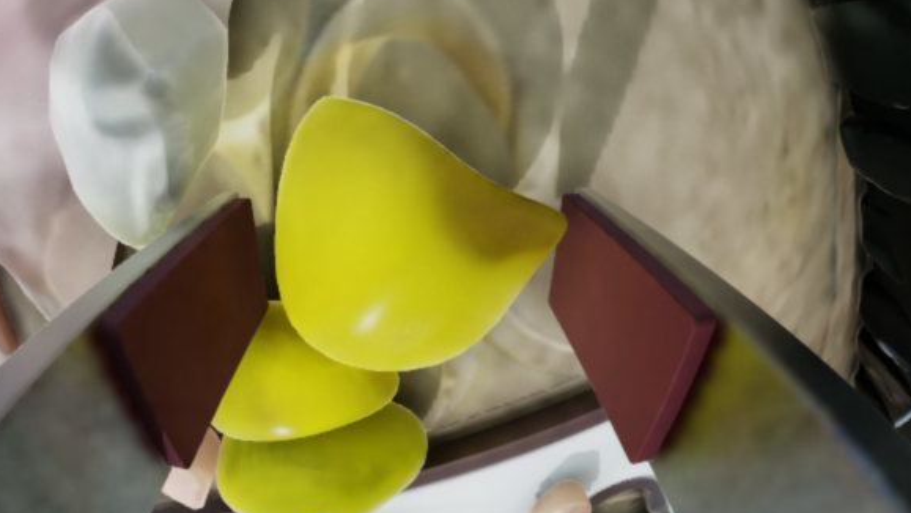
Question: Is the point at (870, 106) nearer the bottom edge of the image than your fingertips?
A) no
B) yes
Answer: A) no

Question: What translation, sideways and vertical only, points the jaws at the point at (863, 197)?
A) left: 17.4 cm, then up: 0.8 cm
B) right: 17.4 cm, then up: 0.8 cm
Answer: B) right: 17.4 cm, then up: 0.8 cm

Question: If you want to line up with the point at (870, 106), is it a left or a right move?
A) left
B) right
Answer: B) right

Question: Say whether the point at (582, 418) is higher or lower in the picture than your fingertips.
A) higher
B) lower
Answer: B) lower

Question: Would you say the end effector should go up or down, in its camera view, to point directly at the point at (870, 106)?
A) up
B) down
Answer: A) up

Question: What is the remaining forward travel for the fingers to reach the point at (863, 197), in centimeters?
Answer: 1.7 cm

